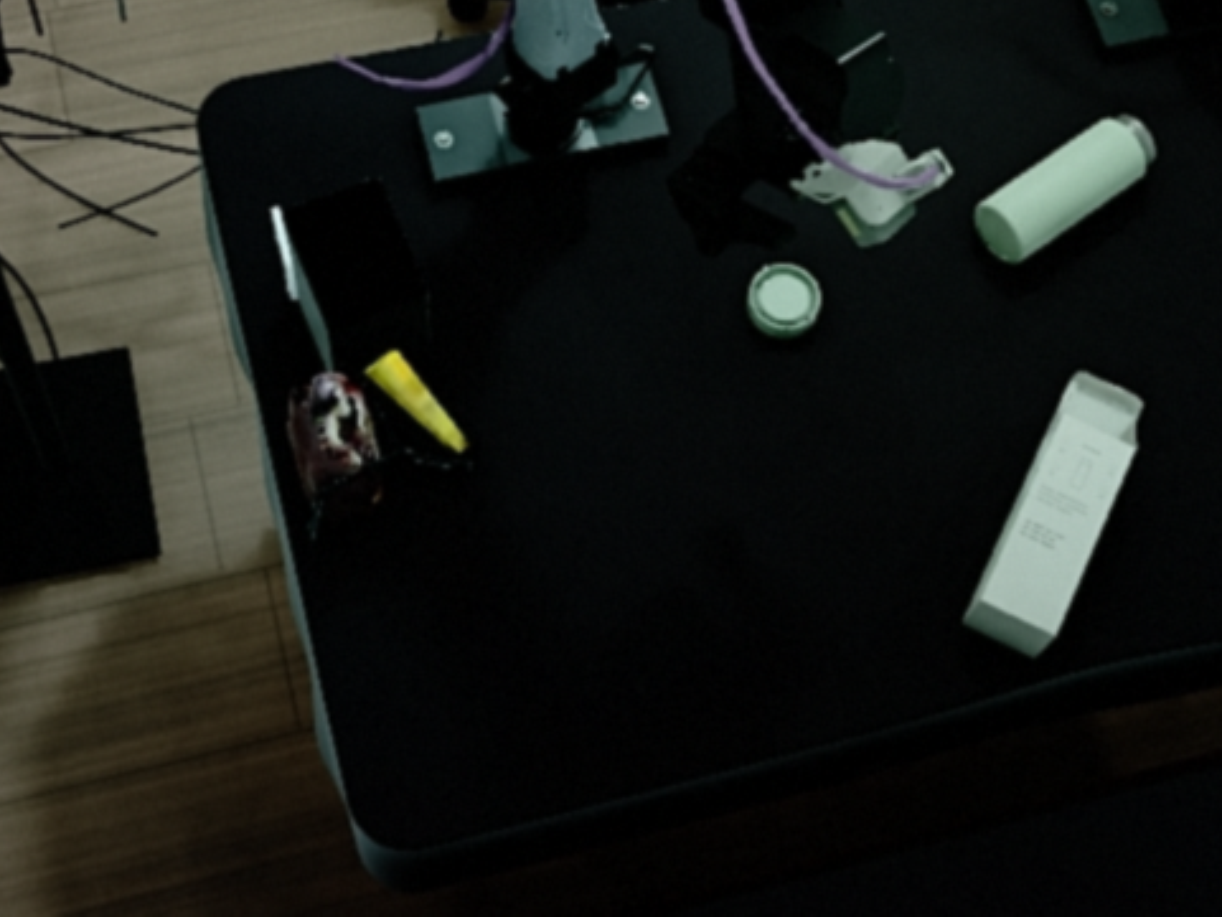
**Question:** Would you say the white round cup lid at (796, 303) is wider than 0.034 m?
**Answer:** yes

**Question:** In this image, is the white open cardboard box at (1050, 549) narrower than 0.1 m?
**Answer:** yes

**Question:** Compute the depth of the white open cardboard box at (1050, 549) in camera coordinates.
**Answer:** 1.62 m

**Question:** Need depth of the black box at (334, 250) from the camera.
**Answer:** 1.59 m

